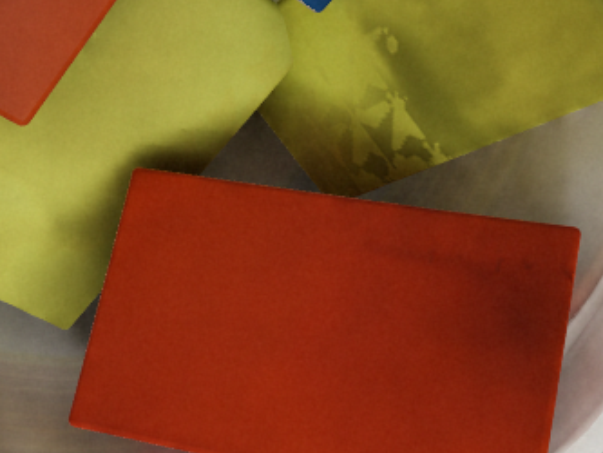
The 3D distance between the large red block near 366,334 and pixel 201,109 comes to 0.038 m.
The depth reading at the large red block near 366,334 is 0.130 m.
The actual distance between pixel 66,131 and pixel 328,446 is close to 0.053 m.
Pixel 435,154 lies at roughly 0.138 m from the camera.
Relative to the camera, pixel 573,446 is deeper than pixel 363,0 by 0.022 m.
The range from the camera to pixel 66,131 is 0.140 m.
